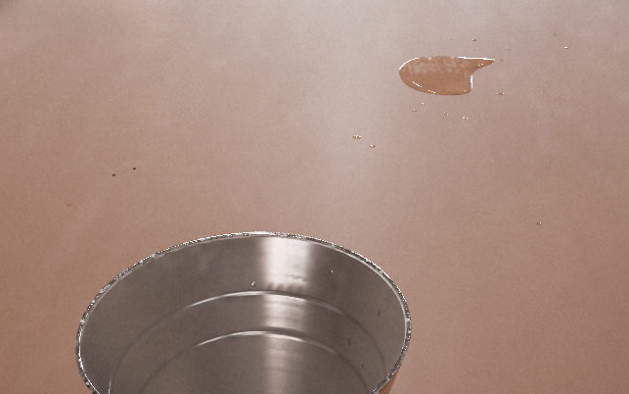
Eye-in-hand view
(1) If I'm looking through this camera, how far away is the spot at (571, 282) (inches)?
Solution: Approximately 12.4 in
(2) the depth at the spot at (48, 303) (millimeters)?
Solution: Approximately 308 mm
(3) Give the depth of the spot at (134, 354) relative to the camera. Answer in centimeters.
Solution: Approximately 11.8 cm
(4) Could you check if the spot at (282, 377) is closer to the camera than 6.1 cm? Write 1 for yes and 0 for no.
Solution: 0
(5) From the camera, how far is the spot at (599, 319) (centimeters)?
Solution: Approximately 29.4 cm
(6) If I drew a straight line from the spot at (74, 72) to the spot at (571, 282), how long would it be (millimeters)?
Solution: Approximately 418 mm
